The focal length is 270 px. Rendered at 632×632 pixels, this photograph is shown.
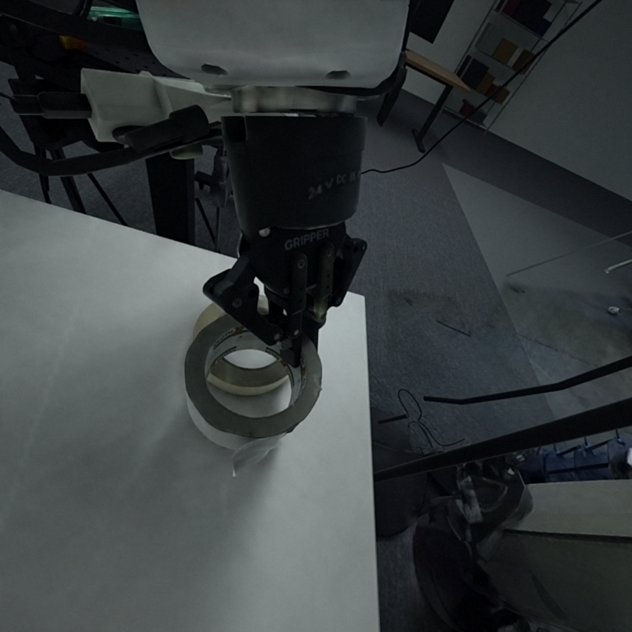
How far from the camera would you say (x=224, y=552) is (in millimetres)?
206

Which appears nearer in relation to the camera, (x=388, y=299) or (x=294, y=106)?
(x=294, y=106)

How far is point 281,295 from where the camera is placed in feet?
0.588

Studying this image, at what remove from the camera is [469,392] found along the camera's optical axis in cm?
136.6

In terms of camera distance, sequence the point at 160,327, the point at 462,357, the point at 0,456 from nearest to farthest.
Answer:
the point at 0,456 → the point at 160,327 → the point at 462,357

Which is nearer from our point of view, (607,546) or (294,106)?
(294,106)

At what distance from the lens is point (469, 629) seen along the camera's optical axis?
0.756 metres

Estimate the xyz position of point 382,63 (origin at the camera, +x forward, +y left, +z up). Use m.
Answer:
(0.066, -0.016, 0.063)

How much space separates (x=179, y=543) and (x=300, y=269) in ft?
0.729

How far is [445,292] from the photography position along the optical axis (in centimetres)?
178.5

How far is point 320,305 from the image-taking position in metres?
0.207

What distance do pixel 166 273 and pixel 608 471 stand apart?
1669mm

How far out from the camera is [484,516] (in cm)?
67.7

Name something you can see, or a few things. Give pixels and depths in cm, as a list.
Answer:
- grey tape roll (218, 345): 21.3 cm

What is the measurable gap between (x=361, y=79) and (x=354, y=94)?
25mm

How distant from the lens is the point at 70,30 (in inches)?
2.79

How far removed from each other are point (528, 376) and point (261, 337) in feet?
6.359

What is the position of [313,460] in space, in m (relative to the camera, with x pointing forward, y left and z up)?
(0.263, 0.003, -0.141)
